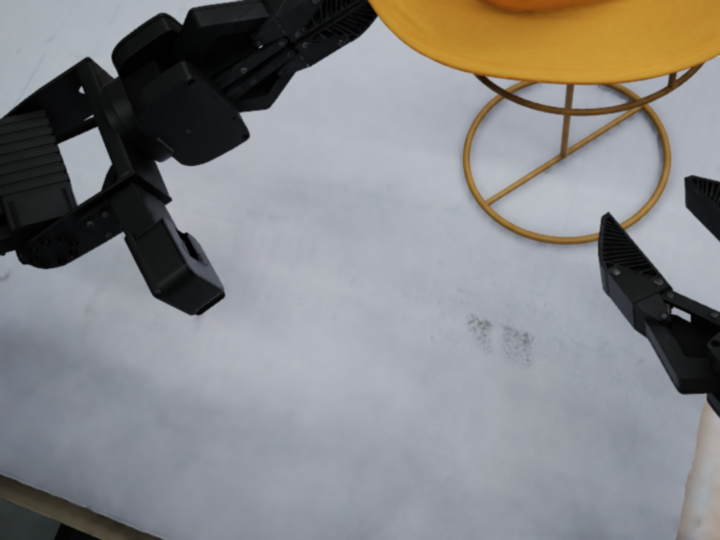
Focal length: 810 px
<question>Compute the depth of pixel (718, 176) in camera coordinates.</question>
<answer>Close to 62.0 cm.</answer>
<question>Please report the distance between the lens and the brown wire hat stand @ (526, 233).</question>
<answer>Depth: 62.2 cm.</answer>
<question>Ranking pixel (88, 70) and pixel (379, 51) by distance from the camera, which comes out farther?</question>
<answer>Probably pixel (379, 51).</answer>
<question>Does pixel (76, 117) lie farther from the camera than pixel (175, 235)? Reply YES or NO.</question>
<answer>YES</answer>
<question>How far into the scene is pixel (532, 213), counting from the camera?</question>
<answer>About 63.4 cm from the camera.</answer>
